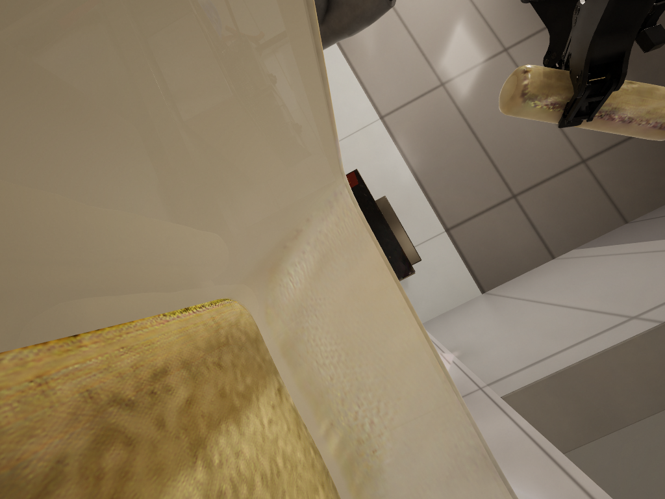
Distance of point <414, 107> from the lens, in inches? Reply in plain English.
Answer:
About 45.5 in from the camera.
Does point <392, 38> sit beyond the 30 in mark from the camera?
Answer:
yes
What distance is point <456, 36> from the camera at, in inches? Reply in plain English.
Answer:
45.8 in.
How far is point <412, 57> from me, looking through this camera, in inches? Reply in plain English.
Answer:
Roughly 46.4 in.
